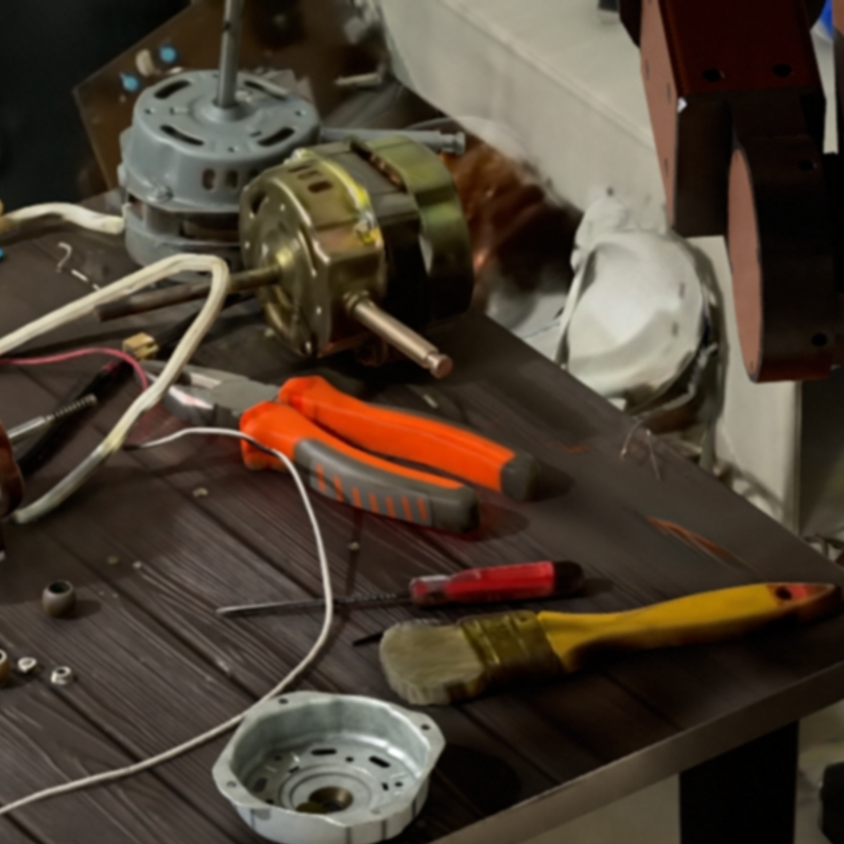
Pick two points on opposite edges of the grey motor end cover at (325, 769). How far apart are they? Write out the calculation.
Physical size: about 8.9 cm
Edge pixels: (231, 738), (423, 802)
Size in pixels = sqrt((423 - 231)^2 + (802 - 738)^2) = 202 px
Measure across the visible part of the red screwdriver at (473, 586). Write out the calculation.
Physical size: about 11.4 cm
Edge pixels: (333, 600), (584, 575)
Size in pixels = sqrt((584 - 333)^2 + (600 - 575)^2) = 252 px
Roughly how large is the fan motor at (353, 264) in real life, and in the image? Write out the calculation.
Physical size: about 10.3 cm
Edge pixels: (340, 351), (373, 140)
Size in pixels = sqrt((373 - 340)^2 + (351 - 140)^2) = 214 px
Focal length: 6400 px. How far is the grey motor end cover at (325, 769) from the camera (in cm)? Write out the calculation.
Distance from the camera = focal length * physical size / size in pixels = 6400 * 8.9 / 202 = 282.0 cm
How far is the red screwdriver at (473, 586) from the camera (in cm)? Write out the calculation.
Distance from the camera = focal length * physical size / size in pixels = 6400 * 11.4 / 252 = 289.5 cm
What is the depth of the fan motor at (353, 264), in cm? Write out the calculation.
Distance from the camera = focal length * physical size / size in pixels = 6400 * 10.3 / 214 = 308.0 cm
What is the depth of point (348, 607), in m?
2.882
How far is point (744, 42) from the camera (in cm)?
166.7
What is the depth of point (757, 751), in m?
2.882
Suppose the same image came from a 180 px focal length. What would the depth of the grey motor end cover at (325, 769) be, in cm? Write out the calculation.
Distance from the camera = focal length * physical size / size in pixels = 180 * 8.9 / 202 = 7.9 cm
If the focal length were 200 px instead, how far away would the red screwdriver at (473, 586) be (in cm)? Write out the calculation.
Distance from the camera = focal length * physical size / size in pixels = 200 * 11.4 / 252 = 9.0 cm
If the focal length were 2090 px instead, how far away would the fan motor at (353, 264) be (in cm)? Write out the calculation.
Distance from the camera = focal length * physical size / size in pixels = 2090 * 10.3 / 214 = 100.6 cm
